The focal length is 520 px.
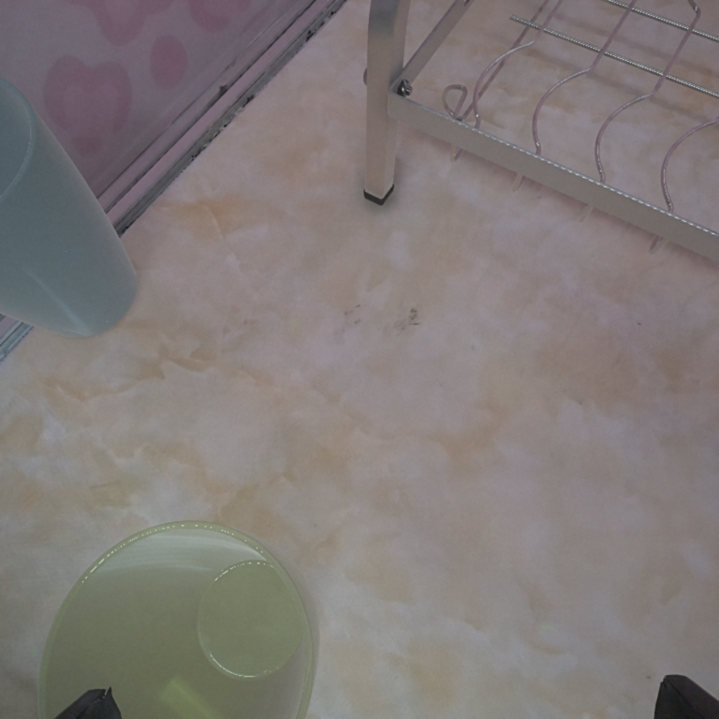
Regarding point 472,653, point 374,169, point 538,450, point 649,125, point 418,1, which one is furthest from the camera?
point 418,1

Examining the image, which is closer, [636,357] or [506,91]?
[636,357]

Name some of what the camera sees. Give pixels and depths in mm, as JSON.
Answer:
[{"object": "silver dish rack", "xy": [385, 49], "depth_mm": 213}]

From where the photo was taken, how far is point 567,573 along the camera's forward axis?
0.793 feet

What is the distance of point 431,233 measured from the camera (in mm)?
302

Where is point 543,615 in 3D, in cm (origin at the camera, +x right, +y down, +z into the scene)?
(8.3, 11.6, 23.6)

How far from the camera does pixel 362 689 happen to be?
0.229 meters

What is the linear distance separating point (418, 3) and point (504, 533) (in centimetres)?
34.8

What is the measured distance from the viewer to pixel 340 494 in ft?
0.840

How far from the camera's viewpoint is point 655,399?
0.267 meters

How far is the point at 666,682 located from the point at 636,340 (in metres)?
0.225

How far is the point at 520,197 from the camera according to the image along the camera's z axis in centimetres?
30.8

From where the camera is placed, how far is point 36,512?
0.844 ft

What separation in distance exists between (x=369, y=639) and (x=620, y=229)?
25.5cm

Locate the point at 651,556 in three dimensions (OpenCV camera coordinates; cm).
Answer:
(13.5, 9.1, 24.3)

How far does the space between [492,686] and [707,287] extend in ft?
0.759

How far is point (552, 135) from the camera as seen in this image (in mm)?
322

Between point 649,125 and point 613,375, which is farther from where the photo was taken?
point 649,125
